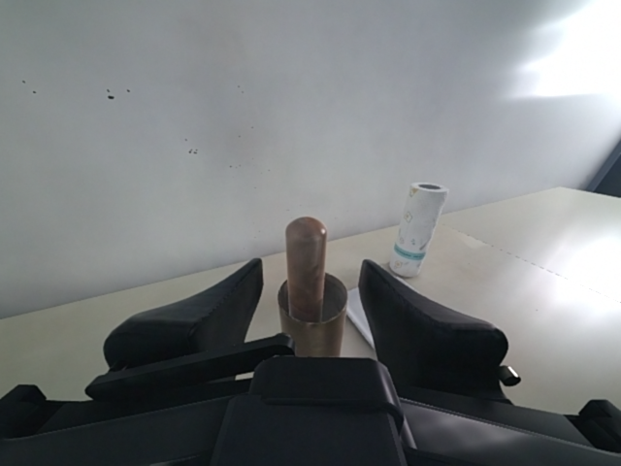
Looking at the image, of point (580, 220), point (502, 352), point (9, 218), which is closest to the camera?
point (502, 352)

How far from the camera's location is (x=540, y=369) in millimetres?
349

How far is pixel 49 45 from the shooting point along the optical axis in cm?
29.6

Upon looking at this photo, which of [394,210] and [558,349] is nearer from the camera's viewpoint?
[558,349]

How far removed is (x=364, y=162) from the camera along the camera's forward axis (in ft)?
2.048

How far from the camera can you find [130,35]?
32.3cm

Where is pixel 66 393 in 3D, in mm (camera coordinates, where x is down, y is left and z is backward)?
(250, 380, -307)

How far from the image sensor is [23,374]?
1.081 ft

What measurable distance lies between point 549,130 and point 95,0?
5.593 feet

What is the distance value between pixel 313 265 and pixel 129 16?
0.504 meters

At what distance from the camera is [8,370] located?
0.334m

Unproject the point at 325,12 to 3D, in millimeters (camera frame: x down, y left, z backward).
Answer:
(-463, -32, -415)

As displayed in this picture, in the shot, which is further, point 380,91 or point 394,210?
point 394,210

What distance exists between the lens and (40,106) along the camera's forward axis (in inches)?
12.49

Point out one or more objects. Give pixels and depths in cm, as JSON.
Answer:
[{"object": "paper towel holder", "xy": [310, 232], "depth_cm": 11.2}, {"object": "white paper towel roll", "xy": [418, 236], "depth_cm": 48.8}]

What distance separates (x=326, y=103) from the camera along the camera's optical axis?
0.497m

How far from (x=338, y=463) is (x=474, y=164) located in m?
1.163

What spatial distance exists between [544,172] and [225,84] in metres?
1.788
